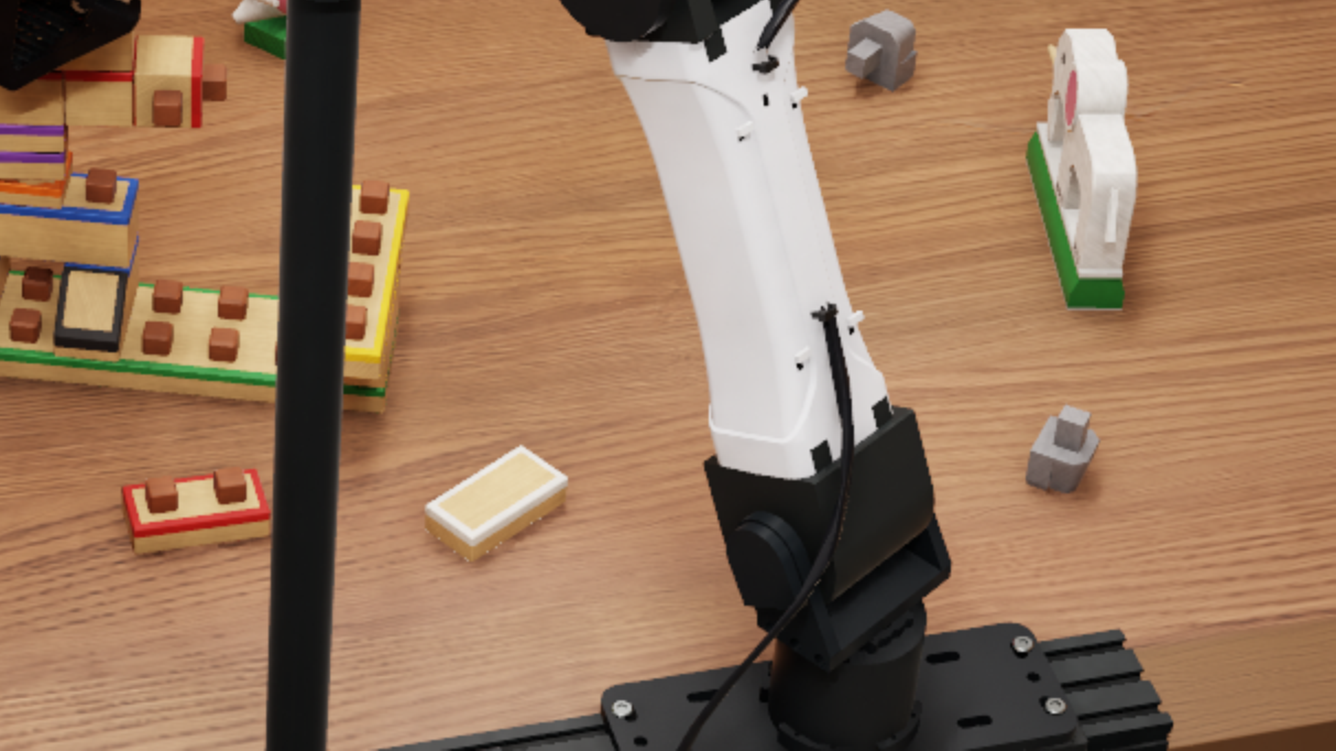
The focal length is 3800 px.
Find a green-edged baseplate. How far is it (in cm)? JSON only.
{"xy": [227, 357], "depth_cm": 181.9}
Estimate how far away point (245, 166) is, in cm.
197.0
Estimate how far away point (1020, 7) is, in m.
2.120
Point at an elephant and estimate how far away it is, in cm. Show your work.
Pixel: (1072, 177)
Edges: (1081, 28), (1081, 309)
Apparent size = 309 - 28 = 281 px
True size: about 14.2 cm
Depth = focal length * true size / apparent size = 3800 * 14.2 / 281 = 192.0 cm
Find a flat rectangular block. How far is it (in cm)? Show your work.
Pixel: (516, 476)
Edges: (476, 473), (514, 532)
Apparent size = sqrt((514 - 476)^2 + (532 - 473)^2) = 70 px
True size: about 3.4 cm
Depth = focal length * true size / apparent size = 3800 * 3.4 / 70 = 184.6 cm
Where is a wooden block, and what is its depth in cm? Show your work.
Pixel: (177, 91)
Edges: (134, 81), (226, 81)
Apparent size = 226 - 134 = 92 px
True size: about 4.4 cm
Depth = focal length * true size / apparent size = 3800 * 4.4 / 92 = 181.7 cm
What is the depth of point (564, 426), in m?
1.823
